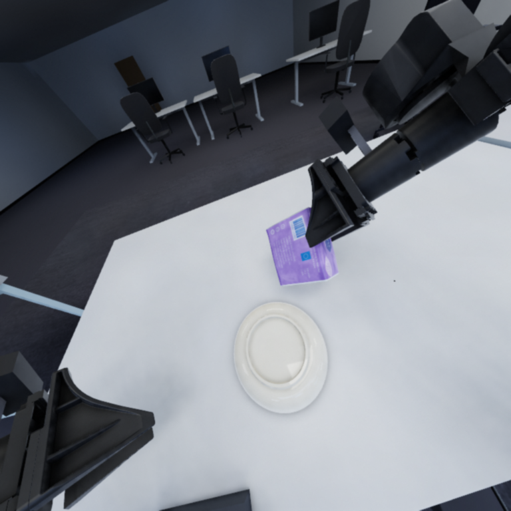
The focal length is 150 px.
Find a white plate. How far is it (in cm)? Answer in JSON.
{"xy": [297, 372], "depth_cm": 24.6}
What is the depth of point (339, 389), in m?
0.244
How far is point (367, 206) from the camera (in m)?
0.185
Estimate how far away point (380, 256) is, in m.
0.352
